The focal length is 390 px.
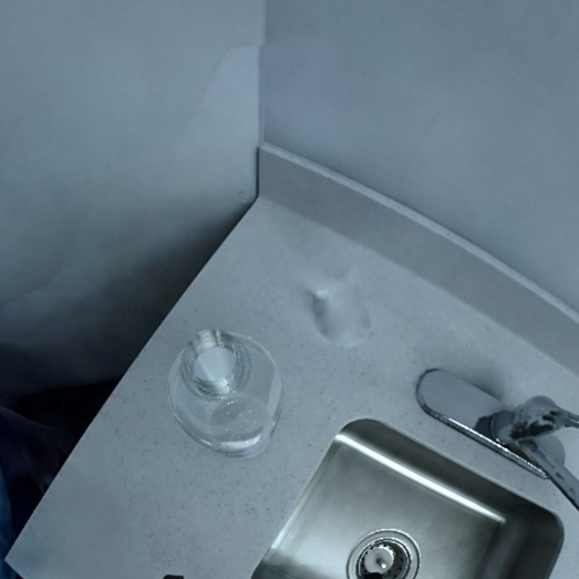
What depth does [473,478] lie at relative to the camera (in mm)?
490

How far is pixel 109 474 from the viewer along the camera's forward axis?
380 millimetres

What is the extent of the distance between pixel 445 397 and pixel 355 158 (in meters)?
0.303

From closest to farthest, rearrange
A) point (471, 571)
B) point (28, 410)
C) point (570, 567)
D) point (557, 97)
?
point (557, 97), point (570, 567), point (471, 571), point (28, 410)

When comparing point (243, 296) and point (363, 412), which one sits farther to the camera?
point (243, 296)

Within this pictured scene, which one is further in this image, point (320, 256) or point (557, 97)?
point (320, 256)

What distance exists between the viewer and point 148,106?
0.382 m

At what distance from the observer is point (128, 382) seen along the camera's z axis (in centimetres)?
43.2

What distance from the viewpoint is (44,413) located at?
1176 millimetres

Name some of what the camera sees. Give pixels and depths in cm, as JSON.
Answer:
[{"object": "sink drain strainer", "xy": [376, 556], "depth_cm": 51.1}, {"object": "clear bottle", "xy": [213, 393], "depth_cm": 17.0}, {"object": "faucet base plate", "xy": [462, 406], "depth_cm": 43.3}, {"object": "faucet handle", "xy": [525, 425], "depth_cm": 36.0}]

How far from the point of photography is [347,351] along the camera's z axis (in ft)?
1.546

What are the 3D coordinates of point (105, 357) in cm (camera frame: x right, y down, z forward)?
(-49.4, 17.9, 96.3)

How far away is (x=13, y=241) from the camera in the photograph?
0.480 metres

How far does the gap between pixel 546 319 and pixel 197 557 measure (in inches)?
20.16

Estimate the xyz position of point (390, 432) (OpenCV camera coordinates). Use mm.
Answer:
(142, 194, 504)

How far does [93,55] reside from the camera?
30.2 cm

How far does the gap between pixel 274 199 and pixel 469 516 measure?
587mm

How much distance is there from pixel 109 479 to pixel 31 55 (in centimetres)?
46.1
